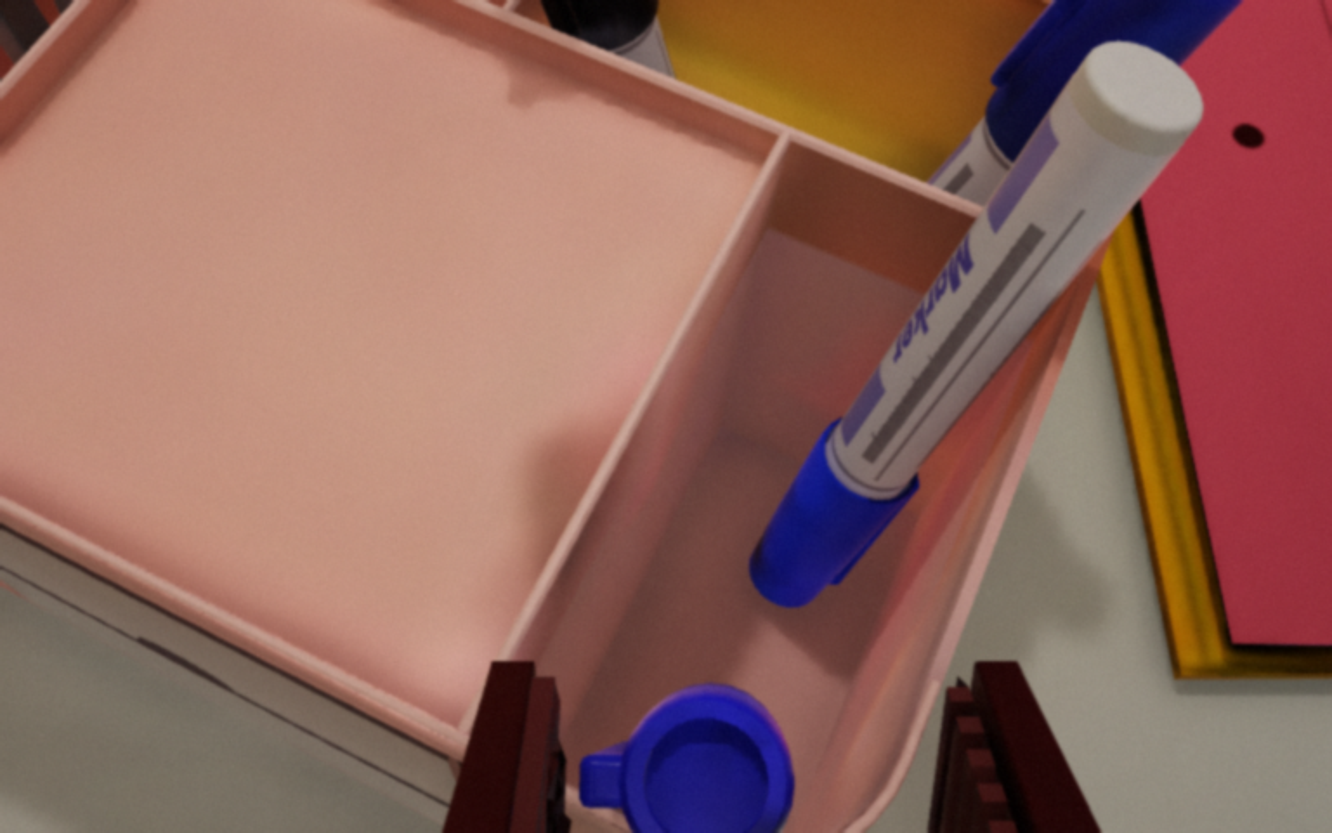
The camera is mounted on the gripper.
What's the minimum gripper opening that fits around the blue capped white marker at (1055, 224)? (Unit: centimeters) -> 1.4 centimeters
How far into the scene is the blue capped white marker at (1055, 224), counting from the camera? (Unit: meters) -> 0.147 meters
